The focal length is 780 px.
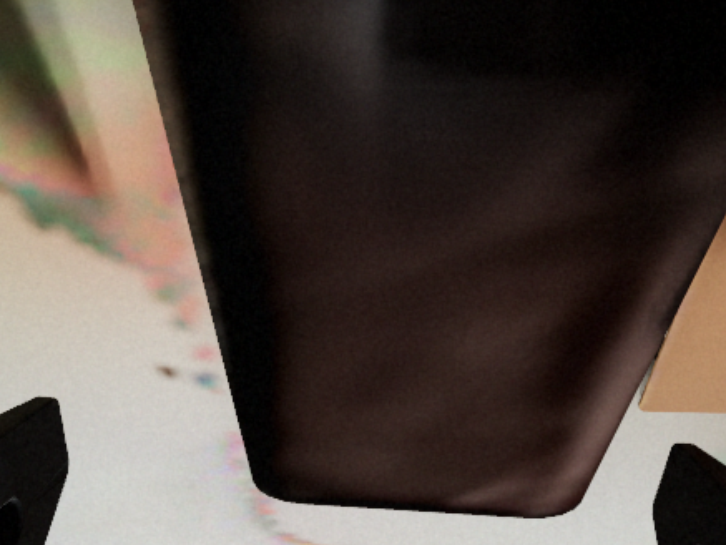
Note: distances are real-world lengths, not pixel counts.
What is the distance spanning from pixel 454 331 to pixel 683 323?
46mm

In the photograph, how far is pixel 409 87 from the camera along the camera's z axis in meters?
0.09

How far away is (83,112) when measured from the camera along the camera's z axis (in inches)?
4.70

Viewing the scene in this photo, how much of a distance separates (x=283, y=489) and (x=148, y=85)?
10.4 centimetres

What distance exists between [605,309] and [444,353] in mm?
28

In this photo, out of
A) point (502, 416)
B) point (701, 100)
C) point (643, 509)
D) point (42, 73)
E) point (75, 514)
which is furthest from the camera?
point (75, 514)

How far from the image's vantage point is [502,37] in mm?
87

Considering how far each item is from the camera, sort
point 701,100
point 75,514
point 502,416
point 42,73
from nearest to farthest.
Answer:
point 701,100, point 42,73, point 502,416, point 75,514

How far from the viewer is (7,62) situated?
0.11 m

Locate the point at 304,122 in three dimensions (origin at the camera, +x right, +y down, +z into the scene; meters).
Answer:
(-0.007, -0.019, 0.099)

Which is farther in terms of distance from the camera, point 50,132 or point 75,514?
point 75,514

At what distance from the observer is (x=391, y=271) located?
0.393 feet

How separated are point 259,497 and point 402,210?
13.9 centimetres

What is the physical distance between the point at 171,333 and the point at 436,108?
0.293ft

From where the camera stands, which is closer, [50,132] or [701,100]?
[701,100]

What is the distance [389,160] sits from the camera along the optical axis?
0.10 meters

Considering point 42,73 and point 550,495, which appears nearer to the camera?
point 42,73

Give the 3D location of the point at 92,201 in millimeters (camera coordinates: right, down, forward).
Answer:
(-46, -12, 134)

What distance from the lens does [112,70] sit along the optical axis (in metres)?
0.11

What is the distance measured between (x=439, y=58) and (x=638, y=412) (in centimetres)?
11.4

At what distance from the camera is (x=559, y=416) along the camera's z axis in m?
0.15

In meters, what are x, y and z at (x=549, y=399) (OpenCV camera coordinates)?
(0.035, 0.024, 0.144)

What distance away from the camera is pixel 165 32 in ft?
0.30
